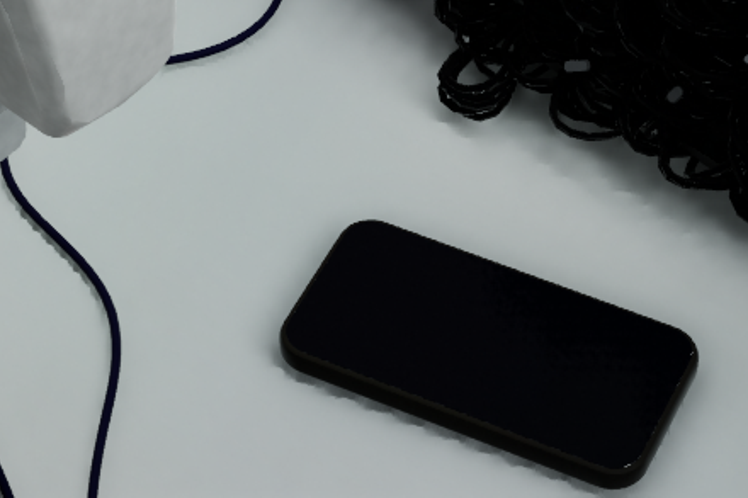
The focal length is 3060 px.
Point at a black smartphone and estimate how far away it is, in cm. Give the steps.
Pixel: (476, 367)
Edge pixels: (309, 281), (672, 421)
Span in the image = sqrt((672 - 309)^2 + (421 - 281)^2) = 389 px
Actual span ≈ 14.0 cm
Distance = focal length * actual span / span in the image = 3060 * 14.0 / 389 = 110.1 cm
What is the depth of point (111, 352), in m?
1.096
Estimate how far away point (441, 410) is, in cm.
106.3
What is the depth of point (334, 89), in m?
1.191
